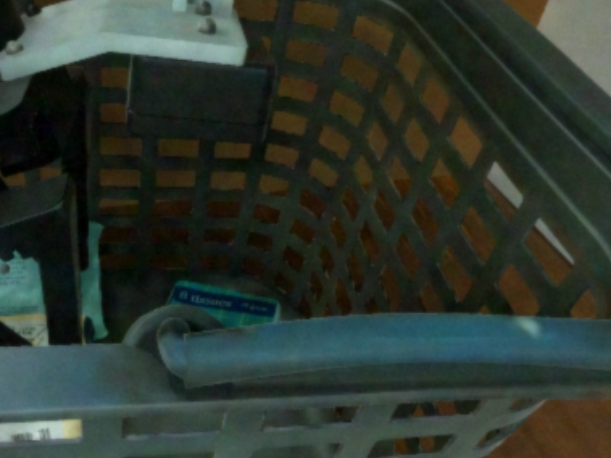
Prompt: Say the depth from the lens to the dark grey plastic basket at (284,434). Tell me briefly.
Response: 184 mm from the camera.

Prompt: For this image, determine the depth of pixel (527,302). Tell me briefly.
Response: I'd estimate 601 mm.

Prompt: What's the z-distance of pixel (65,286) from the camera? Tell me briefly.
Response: I'd estimate 193 mm.

